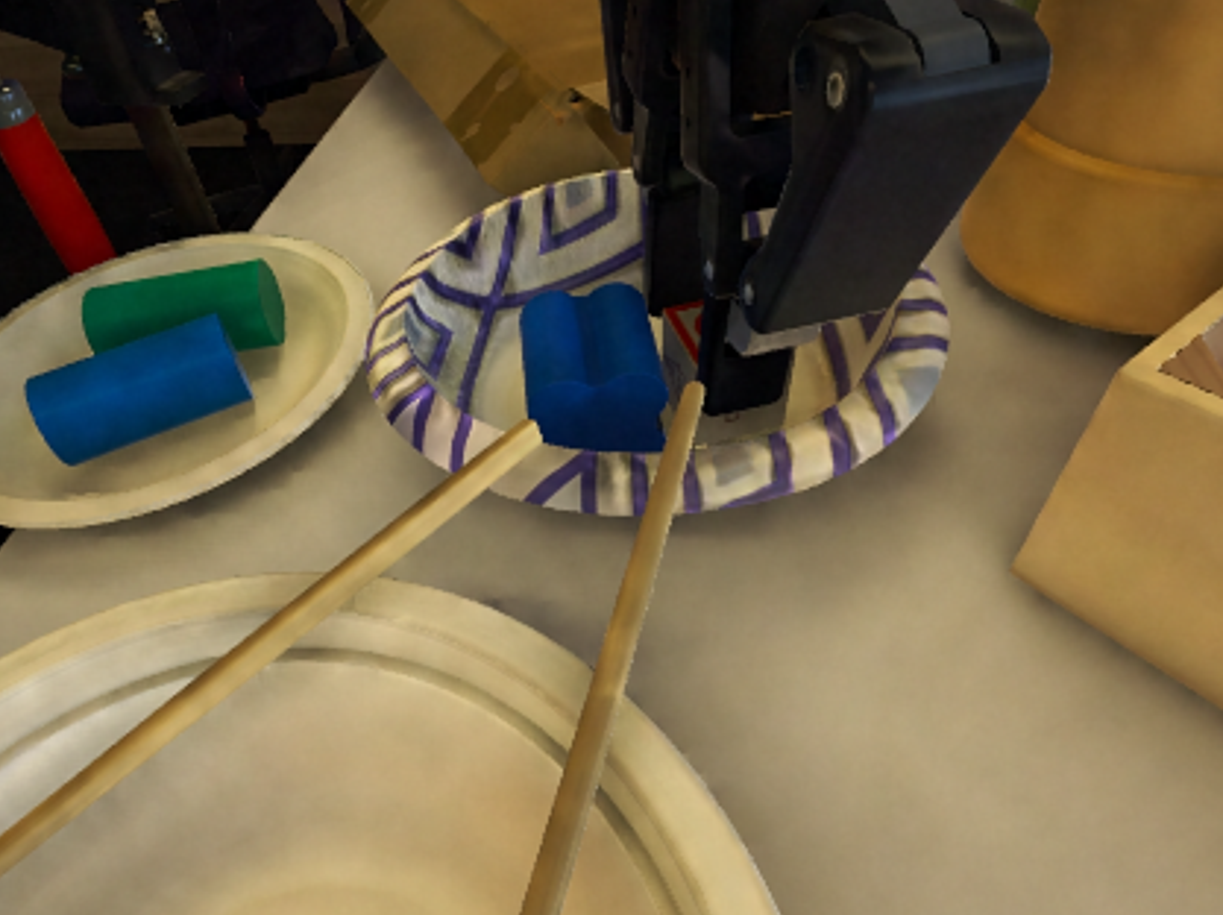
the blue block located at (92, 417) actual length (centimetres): 6.0
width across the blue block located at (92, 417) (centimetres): 2.9
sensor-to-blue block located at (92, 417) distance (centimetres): 24.1
